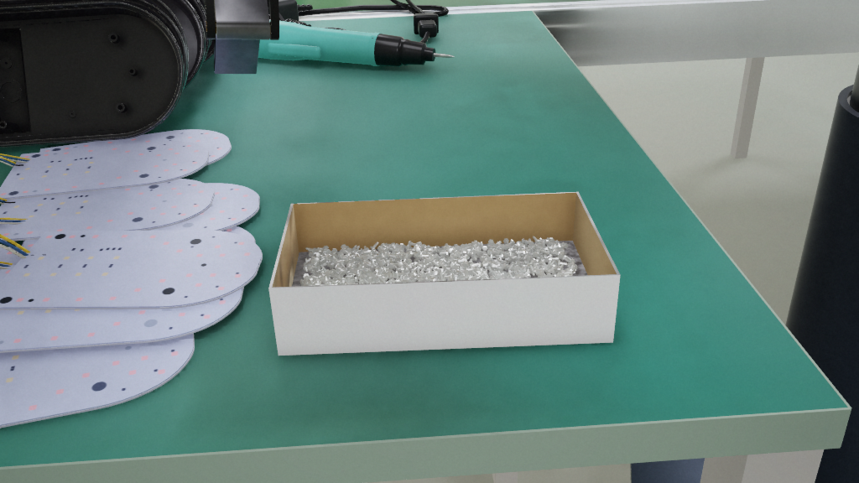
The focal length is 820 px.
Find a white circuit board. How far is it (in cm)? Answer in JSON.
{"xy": [197, 257], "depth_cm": 51.7}
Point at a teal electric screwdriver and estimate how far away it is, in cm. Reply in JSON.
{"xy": [349, 49], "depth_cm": 87.0}
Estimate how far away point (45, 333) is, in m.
0.451
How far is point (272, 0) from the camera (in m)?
0.400
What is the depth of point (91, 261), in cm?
51.5
